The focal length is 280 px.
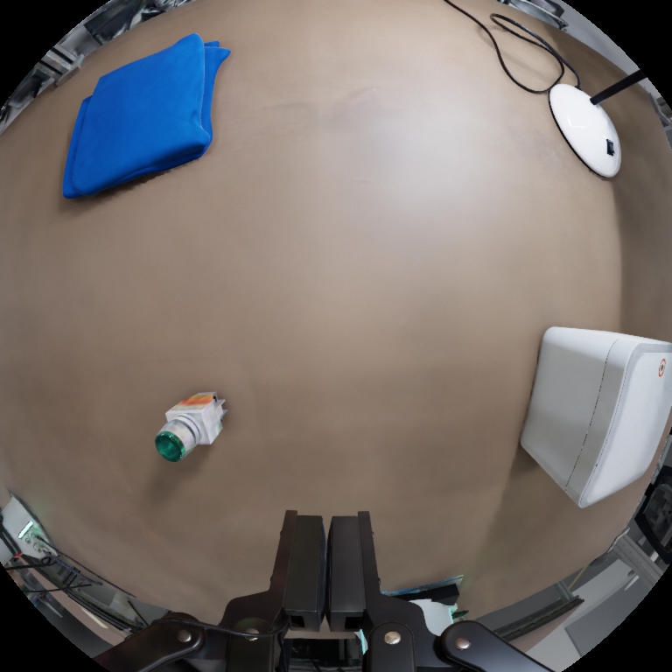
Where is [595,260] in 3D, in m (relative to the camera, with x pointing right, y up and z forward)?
(0.305, 0.089, 0.219)

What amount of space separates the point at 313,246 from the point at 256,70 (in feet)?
0.698

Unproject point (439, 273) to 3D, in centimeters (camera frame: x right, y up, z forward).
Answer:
(8.9, 5.4, 22.4)

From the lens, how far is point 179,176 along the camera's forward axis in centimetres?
20.7

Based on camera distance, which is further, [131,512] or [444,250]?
[131,512]

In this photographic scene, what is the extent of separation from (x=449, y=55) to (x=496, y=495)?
1.724 ft

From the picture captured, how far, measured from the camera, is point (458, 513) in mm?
269

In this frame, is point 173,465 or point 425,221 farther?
point 173,465

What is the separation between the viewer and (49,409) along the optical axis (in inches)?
9.83

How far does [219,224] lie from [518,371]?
0.317m

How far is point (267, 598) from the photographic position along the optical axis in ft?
0.184

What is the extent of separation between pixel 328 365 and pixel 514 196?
24.5cm

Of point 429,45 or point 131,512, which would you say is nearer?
point 429,45

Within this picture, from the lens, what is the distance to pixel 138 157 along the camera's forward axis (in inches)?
6.98

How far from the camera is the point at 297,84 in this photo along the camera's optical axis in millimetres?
191

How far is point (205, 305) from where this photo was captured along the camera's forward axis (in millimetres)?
228

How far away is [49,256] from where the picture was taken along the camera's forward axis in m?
0.214
